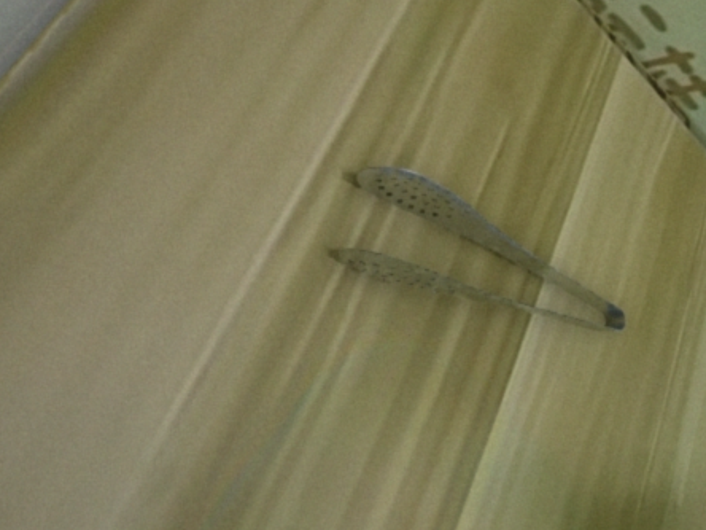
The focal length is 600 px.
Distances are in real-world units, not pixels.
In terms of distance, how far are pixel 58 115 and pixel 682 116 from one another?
0.379 metres

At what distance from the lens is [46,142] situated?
211 millimetres

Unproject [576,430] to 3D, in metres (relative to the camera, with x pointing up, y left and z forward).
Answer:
(-0.090, -0.121, 0.313)

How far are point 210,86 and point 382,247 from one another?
9.7cm

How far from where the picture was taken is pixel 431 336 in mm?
276

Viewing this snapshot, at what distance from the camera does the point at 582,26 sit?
1.160 ft

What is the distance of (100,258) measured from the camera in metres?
0.215

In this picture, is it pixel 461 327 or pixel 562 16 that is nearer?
pixel 461 327

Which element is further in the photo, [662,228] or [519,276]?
[662,228]

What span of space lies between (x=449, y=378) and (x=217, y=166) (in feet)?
0.458

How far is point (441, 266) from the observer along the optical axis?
0.283 m

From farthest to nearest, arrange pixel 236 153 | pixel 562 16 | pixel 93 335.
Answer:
1. pixel 562 16
2. pixel 236 153
3. pixel 93 335

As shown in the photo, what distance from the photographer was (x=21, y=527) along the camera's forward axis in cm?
19.6

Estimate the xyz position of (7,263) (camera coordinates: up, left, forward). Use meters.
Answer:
(0.000, 0.110, 0.202)

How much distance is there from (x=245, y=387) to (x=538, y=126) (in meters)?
0.211

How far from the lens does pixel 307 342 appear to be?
24.7 centimetres

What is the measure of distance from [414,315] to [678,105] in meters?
0.267

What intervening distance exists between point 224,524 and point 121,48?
0.178 m

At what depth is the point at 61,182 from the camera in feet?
0.696

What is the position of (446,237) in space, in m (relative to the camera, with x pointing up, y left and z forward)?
(0.013, -0.045, 0.286)

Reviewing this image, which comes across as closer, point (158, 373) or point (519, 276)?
point (158, 373)

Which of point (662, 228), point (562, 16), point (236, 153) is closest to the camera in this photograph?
point (236, 153)

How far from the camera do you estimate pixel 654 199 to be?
369 millimetres
